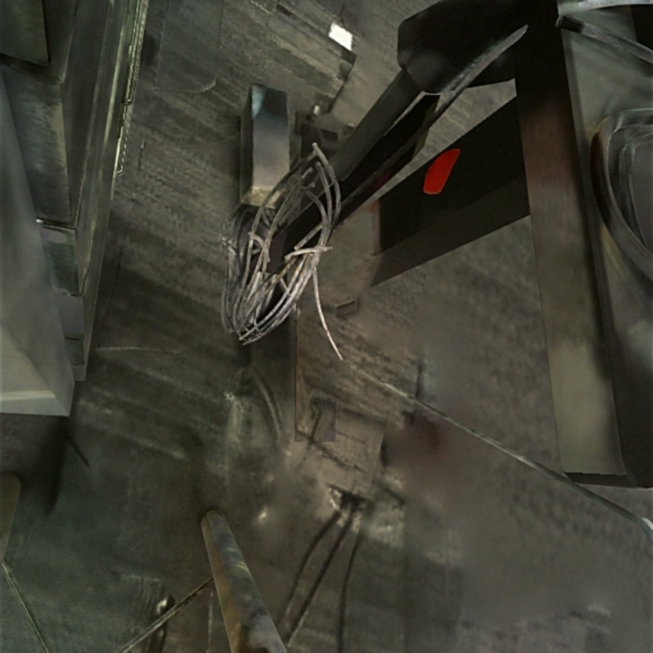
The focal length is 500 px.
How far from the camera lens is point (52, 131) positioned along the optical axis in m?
0.122

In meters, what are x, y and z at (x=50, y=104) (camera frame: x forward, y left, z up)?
(0.112, 0.062, 0.050)

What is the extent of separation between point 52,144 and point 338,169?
0.856 ft

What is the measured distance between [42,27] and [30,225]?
8.4 centimetres

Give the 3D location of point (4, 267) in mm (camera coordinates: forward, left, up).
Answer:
(132, 84, 15)

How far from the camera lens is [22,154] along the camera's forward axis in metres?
0.132

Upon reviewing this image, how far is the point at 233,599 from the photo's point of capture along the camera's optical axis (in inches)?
17.65

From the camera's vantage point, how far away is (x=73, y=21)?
0.359 feet

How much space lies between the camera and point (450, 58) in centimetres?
24.5

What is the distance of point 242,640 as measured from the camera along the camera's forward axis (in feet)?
1.233

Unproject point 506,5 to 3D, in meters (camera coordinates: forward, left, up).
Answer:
(0.215, -0.077, 0.137)

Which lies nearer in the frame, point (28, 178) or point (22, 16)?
point (22, 16)

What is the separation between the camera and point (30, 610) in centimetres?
50.0

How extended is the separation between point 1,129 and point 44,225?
0.237 ft

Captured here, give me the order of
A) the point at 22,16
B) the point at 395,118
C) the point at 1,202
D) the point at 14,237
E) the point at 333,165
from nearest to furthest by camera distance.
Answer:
the point at 22,16 → the point at 1,202 → the point at 14,237 → the point at 395,118 → the point at 333,165

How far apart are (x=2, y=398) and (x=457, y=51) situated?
1.292 ft

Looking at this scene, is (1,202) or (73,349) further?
(73,349)

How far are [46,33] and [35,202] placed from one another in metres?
0.078

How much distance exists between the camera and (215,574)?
54.0 centimetres

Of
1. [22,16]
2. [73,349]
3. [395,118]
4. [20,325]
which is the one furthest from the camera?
[73,349]

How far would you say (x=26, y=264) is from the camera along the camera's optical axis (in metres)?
0.163

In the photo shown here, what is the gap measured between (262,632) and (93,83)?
374 millimetres

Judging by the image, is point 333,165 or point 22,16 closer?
point 22,16
